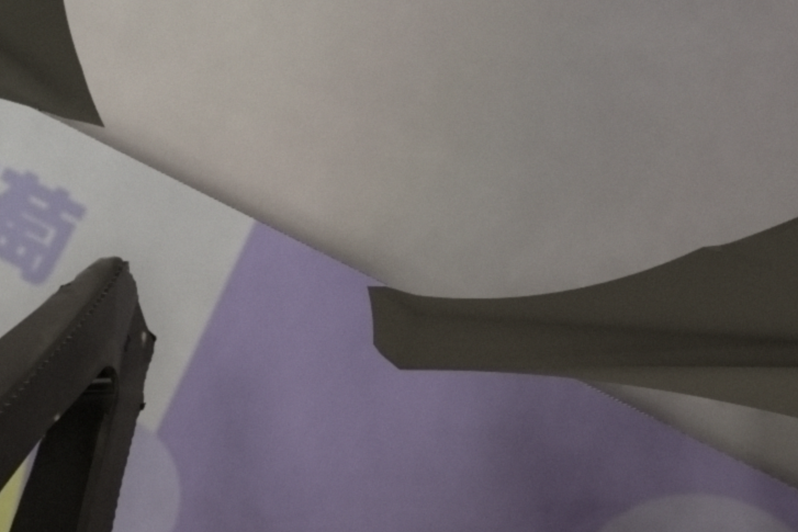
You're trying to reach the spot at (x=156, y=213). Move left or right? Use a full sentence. Relative to my fingers, the spot at (x=156, y=213) is on my left.
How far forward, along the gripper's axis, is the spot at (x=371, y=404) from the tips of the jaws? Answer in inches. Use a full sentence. The forward offset of the spot at (x=371, y=404) from the gripper's fingertips along the tool axis is 0.5 inches.
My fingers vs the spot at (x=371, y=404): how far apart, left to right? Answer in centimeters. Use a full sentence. For the fingers to line up with the spot at (x=371, y=404), the hand should shift 1.6 centimeters to the left.
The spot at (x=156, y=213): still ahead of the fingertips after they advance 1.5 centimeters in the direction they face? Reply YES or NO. YES
